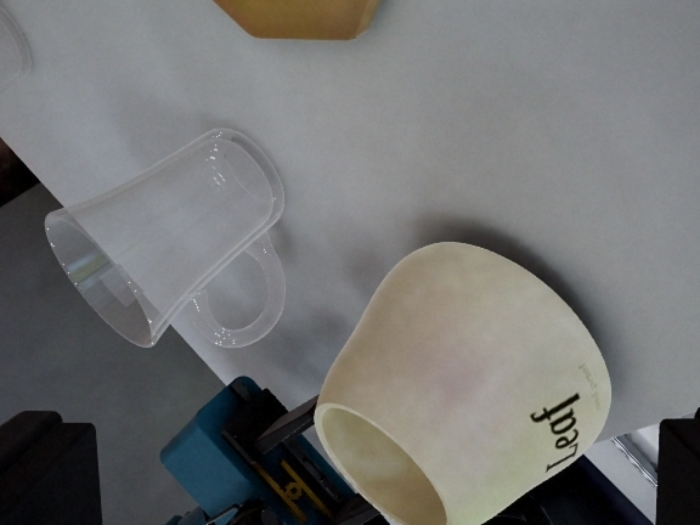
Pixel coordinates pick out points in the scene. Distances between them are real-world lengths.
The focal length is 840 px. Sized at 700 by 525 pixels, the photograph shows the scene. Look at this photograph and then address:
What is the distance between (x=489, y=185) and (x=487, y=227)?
0.023m

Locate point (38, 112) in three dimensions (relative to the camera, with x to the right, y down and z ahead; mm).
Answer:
(-235, -113, 633)

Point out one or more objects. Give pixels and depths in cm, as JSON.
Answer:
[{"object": "clear mug", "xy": [209, 193], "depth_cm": 41.2}, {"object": "flower pot", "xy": [451, 372], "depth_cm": 31.0}]

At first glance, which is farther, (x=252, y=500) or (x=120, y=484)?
(x=120, y=484)

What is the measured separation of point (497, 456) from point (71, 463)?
0.853 ft

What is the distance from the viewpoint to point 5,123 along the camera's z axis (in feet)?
2.301

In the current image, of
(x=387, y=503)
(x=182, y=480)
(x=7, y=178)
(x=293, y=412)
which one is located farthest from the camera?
(x=7, y=178)

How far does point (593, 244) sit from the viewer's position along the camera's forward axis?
12.47 inches

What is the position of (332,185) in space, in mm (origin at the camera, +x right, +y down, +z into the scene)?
(-9, -38, 415)

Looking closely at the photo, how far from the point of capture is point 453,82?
0.316m

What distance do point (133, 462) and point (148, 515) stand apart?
6.3 cm

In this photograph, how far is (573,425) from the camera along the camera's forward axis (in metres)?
0.324

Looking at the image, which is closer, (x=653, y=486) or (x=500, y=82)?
(x=500, y=82)

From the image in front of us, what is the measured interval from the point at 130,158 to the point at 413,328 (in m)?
0.313

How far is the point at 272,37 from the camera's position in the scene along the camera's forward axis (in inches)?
14.17

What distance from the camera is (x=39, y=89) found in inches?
23.77

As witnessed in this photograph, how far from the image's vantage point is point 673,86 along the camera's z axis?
0.254 metres

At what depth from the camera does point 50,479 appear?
0.205 ft
